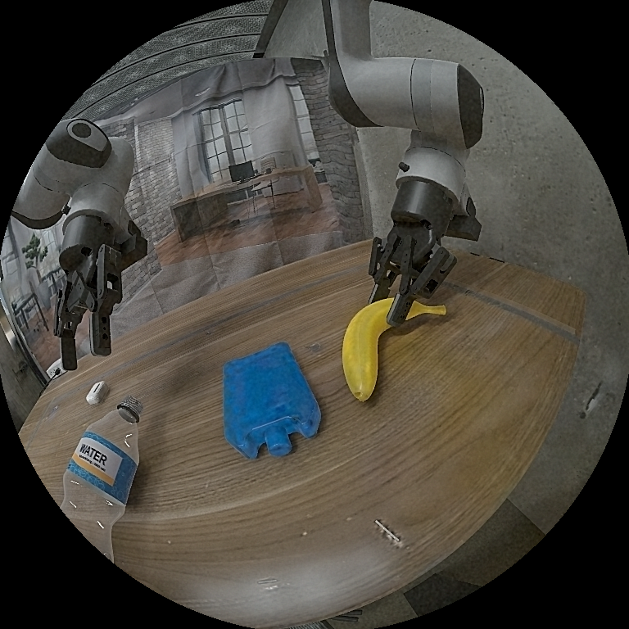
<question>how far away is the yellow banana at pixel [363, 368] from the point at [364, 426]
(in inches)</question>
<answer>2.0 inches.</answer>
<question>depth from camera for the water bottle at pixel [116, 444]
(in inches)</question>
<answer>4.8 inches.</answer>
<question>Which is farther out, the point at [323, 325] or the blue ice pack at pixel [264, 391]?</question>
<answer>The point at [323, 325].</answer>
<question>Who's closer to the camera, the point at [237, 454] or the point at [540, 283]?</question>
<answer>The point at [237, 454].</answer>
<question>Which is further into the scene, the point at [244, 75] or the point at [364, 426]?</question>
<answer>The point at [244, 75].</answer>
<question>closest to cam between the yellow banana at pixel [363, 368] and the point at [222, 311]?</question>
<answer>The yellow banana at pixel [363, 368].</answer>
